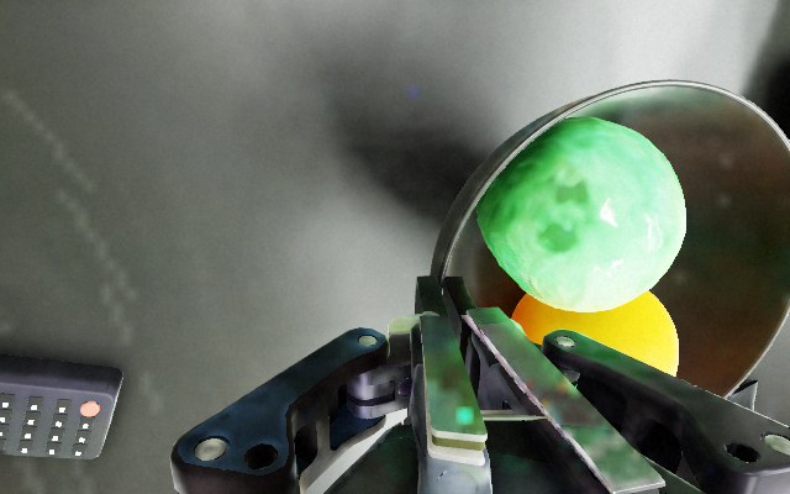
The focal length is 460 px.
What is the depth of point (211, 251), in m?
0.258
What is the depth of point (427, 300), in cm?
15.3
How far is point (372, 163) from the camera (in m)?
0.262
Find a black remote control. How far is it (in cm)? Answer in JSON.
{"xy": [58, 422], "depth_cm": 25.2}
